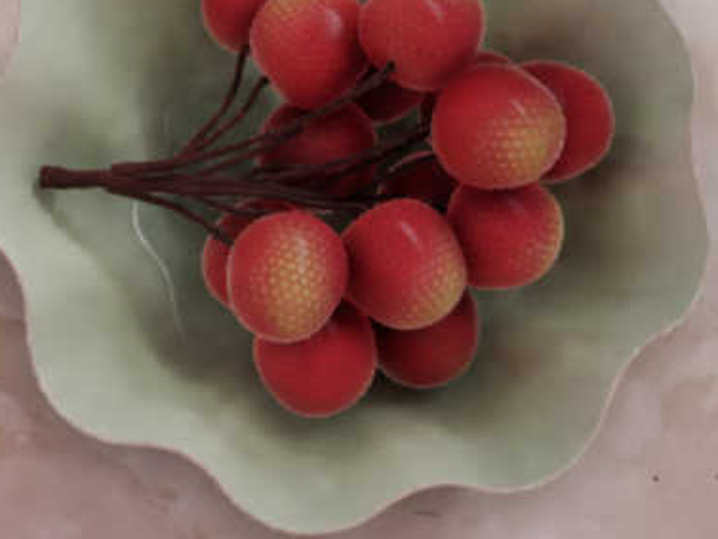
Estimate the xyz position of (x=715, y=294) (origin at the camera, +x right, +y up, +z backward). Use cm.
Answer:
(11.6, -0.8, -111.5)

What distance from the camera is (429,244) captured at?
3.379ft

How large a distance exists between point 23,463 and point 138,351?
51 mm

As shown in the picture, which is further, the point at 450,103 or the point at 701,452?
the point at 701,452

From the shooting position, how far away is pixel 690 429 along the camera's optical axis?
3.612 ft

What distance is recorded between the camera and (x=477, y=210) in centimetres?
104.1

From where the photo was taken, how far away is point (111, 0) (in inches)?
42.72

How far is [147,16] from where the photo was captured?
1.095 metres

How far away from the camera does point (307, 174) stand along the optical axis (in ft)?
3.462

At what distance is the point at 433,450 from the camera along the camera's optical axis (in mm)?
1034

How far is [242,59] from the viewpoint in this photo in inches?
42.03

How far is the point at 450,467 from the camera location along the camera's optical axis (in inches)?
40.35

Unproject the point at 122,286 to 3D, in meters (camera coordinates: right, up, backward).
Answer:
(-0.075, -0.005, -1.076)

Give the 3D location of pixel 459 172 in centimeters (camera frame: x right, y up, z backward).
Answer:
(3.0, 2.9, -102.9)

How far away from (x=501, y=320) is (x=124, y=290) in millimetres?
122

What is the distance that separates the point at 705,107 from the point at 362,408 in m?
0.160

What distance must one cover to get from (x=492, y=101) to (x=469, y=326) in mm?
84

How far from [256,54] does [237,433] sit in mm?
117

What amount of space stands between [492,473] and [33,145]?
17.6 cm
